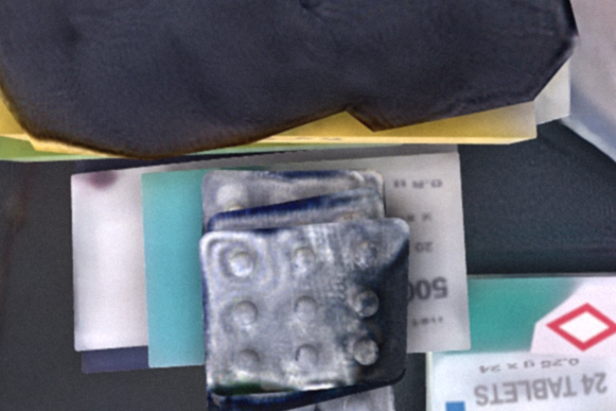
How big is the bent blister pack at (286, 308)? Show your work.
Real span ≈ 6.5 cm
Endpoints: (202, 315), (407, 299)
Apparent span = √((407 - 202)² + (315 - 299)²) = 206 px
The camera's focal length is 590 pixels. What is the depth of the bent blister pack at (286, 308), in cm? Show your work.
Distance from the camera = focal length · real span / apparent span = 590 · 6.5 / 206 = 18.6 cm
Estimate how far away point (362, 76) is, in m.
0.139
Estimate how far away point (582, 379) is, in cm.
27.7
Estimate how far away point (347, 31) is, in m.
0.119
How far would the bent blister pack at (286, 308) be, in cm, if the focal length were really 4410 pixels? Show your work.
Distance from the camera = focal length · real span / apparent span = 4410 · 6.5 / 206 = 139.2 cm
